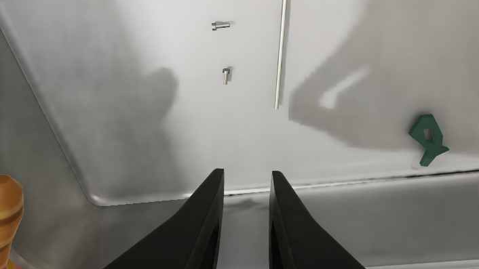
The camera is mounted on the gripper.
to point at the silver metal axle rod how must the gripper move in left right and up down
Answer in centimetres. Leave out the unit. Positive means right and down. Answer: [+1.3, -4.3]
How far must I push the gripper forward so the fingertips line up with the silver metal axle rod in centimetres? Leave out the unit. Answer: 3.6
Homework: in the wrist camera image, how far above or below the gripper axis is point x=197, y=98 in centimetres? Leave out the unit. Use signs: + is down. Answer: -1.1
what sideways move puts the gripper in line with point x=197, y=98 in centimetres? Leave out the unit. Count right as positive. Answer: -2.3
